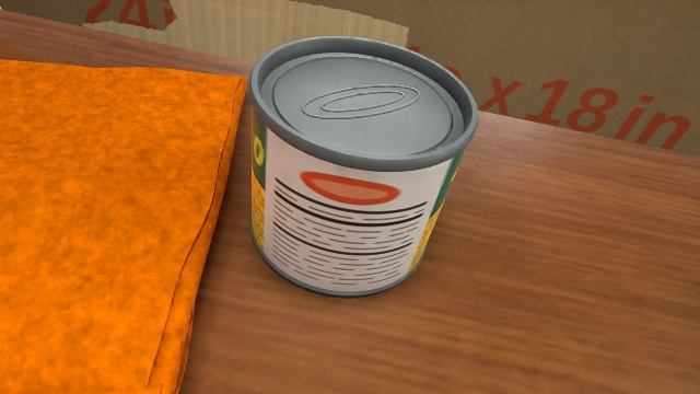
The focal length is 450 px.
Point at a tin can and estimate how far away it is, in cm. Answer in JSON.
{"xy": [396, 238], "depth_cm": 12.5}
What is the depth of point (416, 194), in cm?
11.4
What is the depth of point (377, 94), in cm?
13.1
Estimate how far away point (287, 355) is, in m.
0.125
